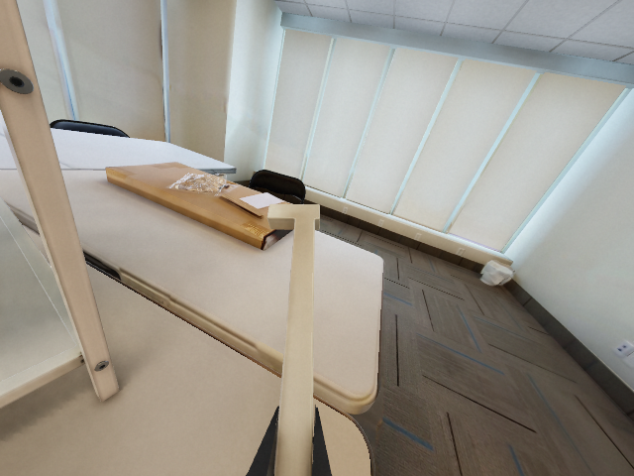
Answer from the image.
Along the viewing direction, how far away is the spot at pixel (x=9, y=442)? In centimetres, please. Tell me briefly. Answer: Close to 19.2 cm.
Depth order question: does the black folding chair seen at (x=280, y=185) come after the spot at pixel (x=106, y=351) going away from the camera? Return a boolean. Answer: True
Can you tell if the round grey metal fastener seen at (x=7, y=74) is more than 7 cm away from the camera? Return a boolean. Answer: True
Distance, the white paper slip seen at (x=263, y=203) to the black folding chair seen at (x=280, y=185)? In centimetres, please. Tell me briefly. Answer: Just about 83.4 cm.
